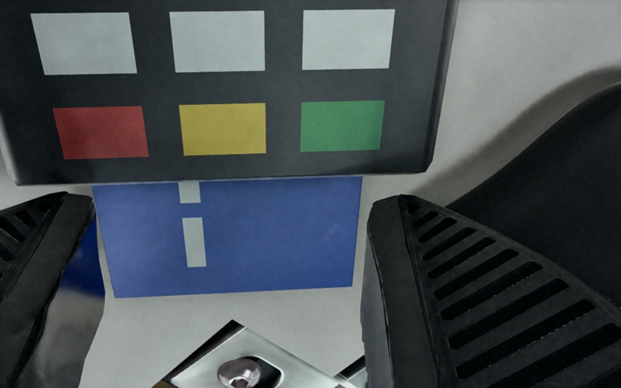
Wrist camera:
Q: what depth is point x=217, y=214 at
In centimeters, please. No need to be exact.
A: ~14 centimeters
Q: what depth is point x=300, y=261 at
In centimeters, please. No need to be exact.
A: ~15 centimeters
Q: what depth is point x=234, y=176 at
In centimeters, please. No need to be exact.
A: ~12 centimeters
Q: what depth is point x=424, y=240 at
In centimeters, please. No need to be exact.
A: ~11 centimeters
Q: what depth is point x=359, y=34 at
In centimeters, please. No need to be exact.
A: ~11 centimeters
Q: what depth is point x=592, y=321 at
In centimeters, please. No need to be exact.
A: ~9 centimeters
